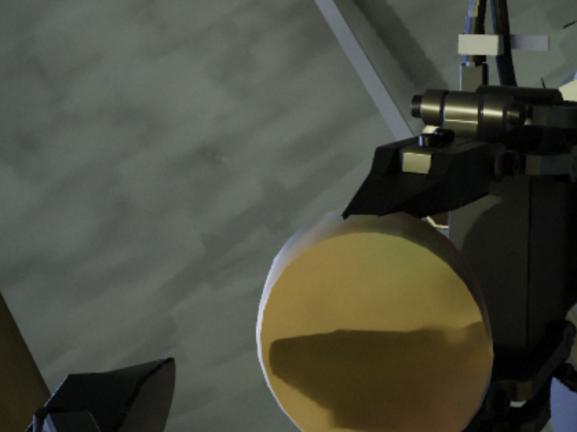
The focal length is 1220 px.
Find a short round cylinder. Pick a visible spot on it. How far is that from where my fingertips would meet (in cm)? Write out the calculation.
Where the fingertips would meet: at (361, 380), depth ≈ 23.4 cm
Short round cylinder: at (361, 372), depth ≈ 25.6 cm
Ahead = object depth - fingertip depth = 25.6 - 23.4 = 2.2 cm
Right of the fingertips ≈ 0.2 cm
Down from the fingertips ≈ 0.4 cm
Total distance = sqrt(ahead^2 + right^2 + down^2) = sqrt(2.2^2 + 0.2^2 + 0.4^2) = 2.2 cm
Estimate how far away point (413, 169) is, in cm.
29.1
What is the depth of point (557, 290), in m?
0.36
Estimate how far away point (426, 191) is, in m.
0.28
